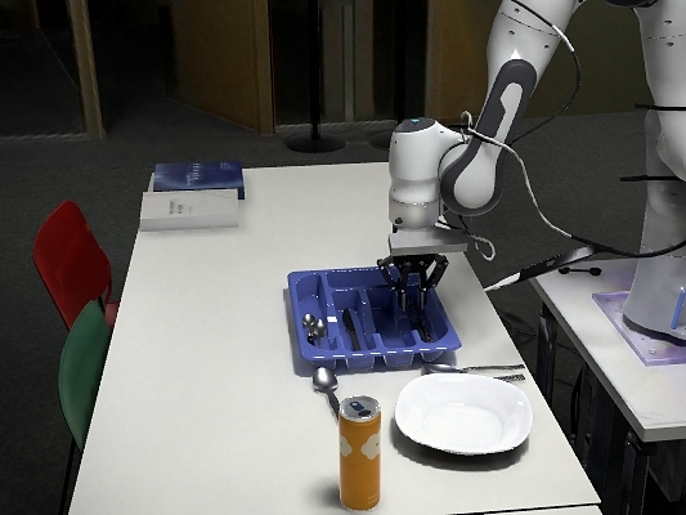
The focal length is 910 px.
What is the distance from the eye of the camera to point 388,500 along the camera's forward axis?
4.239ft

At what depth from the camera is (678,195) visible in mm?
1558

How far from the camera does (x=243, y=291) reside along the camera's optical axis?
189.0 centimetres

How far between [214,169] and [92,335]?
2.676 ft

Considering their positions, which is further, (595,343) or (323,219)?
(323,219)

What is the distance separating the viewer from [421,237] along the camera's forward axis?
1.540 m

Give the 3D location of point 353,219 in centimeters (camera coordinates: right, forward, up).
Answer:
(2.5, 224.0, 9.3)

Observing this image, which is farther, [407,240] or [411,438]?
[407,240]

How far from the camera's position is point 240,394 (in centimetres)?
154.0

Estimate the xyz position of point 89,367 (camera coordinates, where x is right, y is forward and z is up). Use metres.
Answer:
(-0.486, 1.740, -0.211)

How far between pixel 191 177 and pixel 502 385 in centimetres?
122.7

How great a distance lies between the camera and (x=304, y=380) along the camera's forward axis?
1.578 metres

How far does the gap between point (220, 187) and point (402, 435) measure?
1.112 meters

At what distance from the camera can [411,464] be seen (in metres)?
1.366

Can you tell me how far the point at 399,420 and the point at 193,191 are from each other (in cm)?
113.0

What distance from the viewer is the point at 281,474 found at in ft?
4.416

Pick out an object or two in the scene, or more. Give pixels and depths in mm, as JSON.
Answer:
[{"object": "blue book", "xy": [166, 183], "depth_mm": 2387}, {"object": "white plate", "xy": [471, 429], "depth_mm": 1436}, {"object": "spoon", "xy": [430, 367], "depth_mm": 1597}, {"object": "orange drink can", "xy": [355, 456], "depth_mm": 1228}, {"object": "white book", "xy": [194, 210], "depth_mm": 2216}]

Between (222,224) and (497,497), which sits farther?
(222,224)
